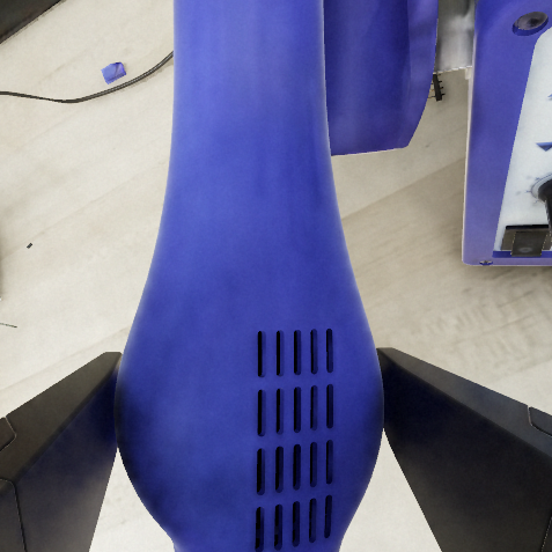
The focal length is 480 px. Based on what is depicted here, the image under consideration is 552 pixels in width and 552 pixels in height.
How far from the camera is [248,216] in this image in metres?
0.084

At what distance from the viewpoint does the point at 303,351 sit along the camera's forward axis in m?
0.086

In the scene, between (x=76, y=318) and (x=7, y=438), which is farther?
(x=76, y=318)

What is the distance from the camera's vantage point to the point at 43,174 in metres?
0.316

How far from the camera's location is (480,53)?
0.103m

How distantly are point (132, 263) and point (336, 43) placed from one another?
16.2 cm

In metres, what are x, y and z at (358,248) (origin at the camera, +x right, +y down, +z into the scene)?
(0.037, -0.013, 0.231)

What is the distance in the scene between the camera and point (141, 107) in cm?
30.8

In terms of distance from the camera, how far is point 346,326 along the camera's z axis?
0.092 meters

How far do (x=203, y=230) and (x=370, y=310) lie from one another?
0.147 metres

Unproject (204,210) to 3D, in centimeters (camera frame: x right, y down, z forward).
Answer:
(-1.3, -1.2, 8.6)

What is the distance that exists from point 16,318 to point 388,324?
0.713 ft

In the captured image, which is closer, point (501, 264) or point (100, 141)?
point (501, 264)

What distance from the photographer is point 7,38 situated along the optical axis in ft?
1.267

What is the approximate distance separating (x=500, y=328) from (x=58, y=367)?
0.219 m

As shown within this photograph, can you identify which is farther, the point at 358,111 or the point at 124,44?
the point at 124,44

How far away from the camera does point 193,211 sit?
0.284ft

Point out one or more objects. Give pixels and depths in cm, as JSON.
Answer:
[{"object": "blue hot air gun", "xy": [225, 315], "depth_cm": 8.1}]
